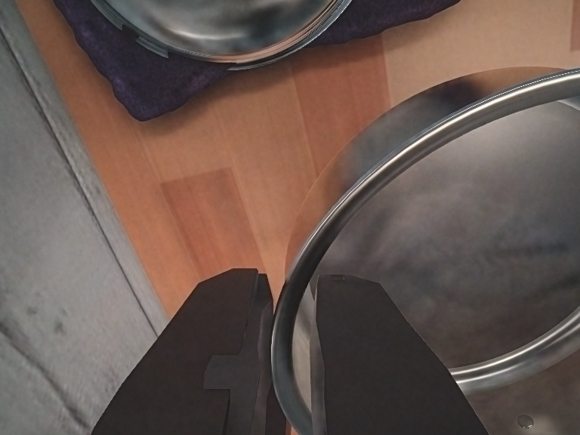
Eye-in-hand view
Measured from the camera, the folded purple cloth near (x=134, y=70) is 12.5 cm away.
Relative to the camera, the point at (x=515, y=336) sits at a depth of 11.3 cm.
The point at (x=38, y=322) and the point at (x=123, y=241) differ in depth, and the closer of them is the point at (x=38, y=322).
The point at (x=214, y=134) sits 14.5 cm from the camera.
The point at (x=100, y=10) sits 11.7 cm from the camera.
